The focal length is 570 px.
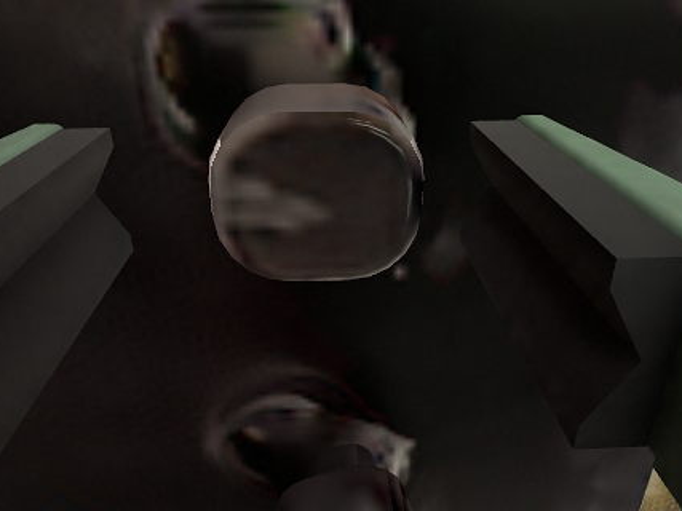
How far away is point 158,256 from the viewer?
13.0 cm

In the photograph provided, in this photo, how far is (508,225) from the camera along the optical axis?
84 millimetres

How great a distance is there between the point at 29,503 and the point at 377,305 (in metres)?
0.116

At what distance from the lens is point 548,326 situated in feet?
0.215

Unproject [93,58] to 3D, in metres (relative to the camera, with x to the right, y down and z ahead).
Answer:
(-0.048, -0.038, 0.111)

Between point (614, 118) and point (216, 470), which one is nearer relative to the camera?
point (614, 118)

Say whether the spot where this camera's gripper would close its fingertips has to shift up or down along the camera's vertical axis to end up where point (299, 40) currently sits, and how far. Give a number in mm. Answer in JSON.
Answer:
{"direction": "up", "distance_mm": 28}

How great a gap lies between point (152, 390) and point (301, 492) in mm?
46

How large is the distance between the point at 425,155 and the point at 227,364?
7.1 centimetres

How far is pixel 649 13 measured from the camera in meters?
0.110

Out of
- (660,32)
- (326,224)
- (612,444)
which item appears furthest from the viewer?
(660,32)

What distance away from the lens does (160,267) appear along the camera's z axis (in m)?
0.131

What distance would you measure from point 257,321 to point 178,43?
0.065 m

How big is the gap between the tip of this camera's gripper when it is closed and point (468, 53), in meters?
0.044

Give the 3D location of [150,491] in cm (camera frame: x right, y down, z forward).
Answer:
(-5.4, 6.7, 16.2)

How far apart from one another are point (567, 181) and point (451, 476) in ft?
0.404

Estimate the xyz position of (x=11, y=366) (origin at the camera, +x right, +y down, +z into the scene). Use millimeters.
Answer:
(-35, 12, 62)

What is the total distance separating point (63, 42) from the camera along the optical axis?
0.109m

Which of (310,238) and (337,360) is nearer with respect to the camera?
(310,238)

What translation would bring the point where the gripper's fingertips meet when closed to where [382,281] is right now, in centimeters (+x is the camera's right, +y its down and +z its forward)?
(1.8, 2.0, 3.5)

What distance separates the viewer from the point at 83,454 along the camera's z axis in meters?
0.155

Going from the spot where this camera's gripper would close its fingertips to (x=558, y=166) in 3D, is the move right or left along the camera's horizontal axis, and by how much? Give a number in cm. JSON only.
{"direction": "right", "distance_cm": 3.4}

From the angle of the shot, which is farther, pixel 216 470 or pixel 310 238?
pixel 216 470

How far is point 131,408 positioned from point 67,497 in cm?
3.9

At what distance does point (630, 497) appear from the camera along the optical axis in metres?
0.171

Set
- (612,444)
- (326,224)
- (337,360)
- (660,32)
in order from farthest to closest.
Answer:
(337,360) → (660,32) → (326,224) → (612,444)

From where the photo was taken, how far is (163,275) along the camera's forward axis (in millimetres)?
132
